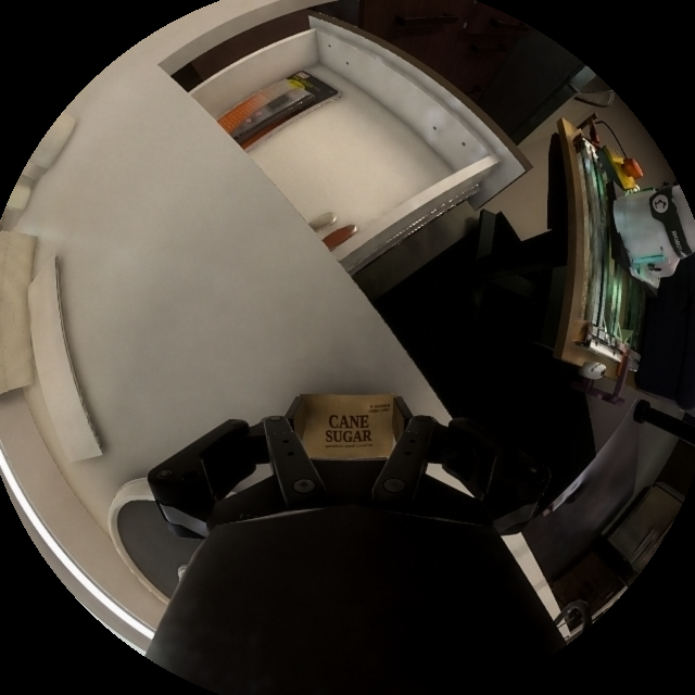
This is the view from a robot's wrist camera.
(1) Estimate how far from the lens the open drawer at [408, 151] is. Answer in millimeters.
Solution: ~296 mm
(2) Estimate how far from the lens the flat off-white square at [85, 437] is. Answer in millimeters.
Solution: ~181 mm
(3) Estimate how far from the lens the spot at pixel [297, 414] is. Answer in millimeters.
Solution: ~132 mm
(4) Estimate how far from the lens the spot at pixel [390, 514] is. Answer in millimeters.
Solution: ~31 mm
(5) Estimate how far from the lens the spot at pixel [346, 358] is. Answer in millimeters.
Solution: ~180 mm
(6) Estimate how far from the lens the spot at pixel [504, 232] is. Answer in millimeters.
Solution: ~978 mm
